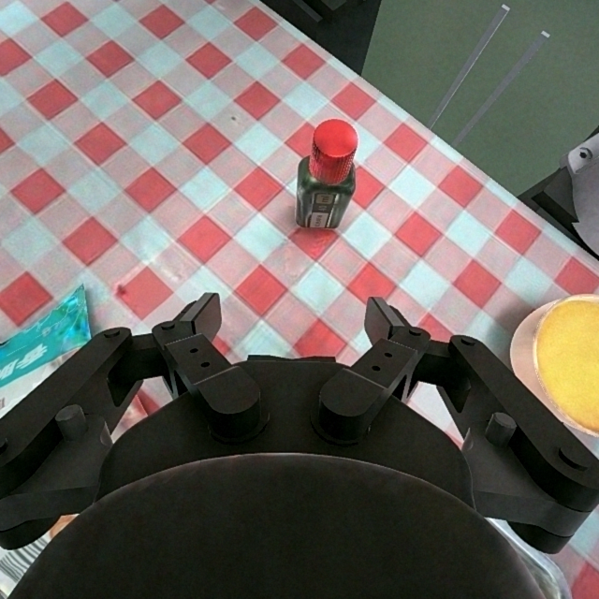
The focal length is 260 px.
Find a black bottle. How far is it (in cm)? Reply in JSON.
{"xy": [321, 205], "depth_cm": 22.3}
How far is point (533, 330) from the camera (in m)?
0.217
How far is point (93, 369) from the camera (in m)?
0.079
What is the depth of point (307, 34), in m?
0.353
